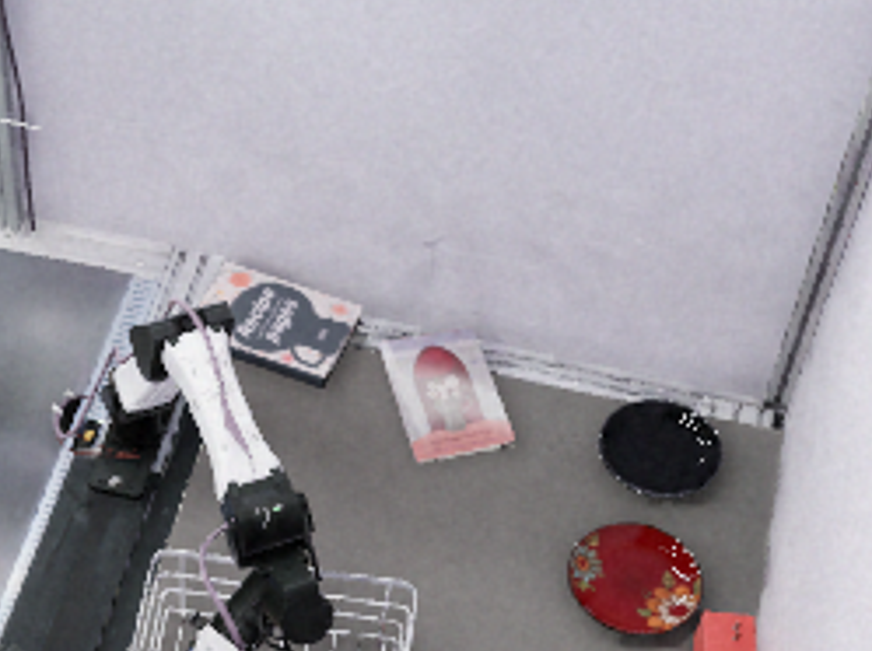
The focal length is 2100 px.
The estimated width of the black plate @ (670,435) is 15 centimetres.
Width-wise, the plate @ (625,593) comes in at 16 centimetres.
